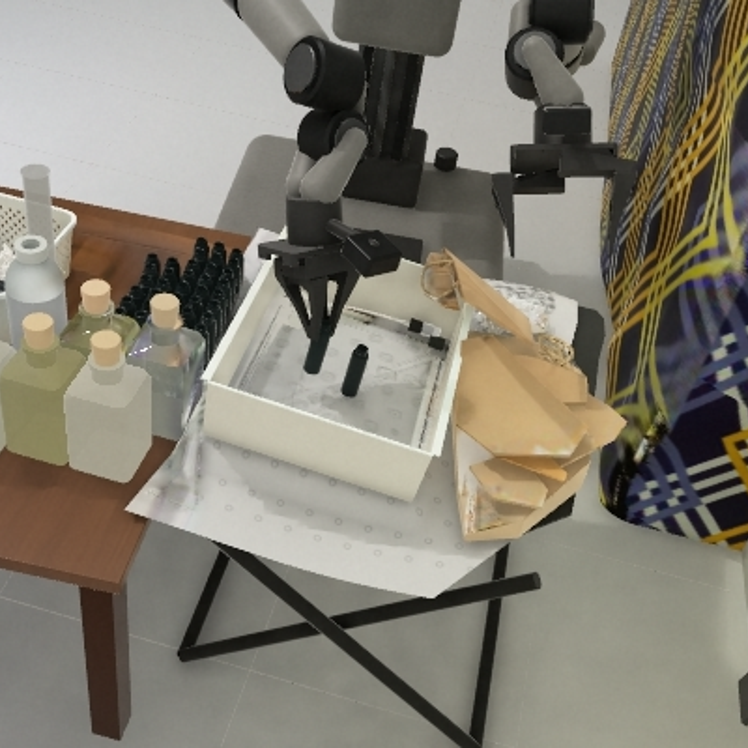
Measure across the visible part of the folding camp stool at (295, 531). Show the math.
True size ≈ 37.9 cm
Opposite edges: (144, 485), (507, 596)
Size in the image = √((507 − 144)² + (596 − 485)²) = 380 px
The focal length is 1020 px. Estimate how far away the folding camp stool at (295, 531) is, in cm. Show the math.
Depth = focal length × true size ÷ size in the image = 1020 × 37.9 ÷ 380 = 101.7 cm
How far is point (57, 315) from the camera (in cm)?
102.8
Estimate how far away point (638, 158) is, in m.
1.842
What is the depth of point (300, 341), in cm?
116.6
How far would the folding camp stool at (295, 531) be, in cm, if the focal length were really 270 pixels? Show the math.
Depth = focal length × true size ÷ size in the image = 270 × 37.9 ÷ 380 = 26.9 cm
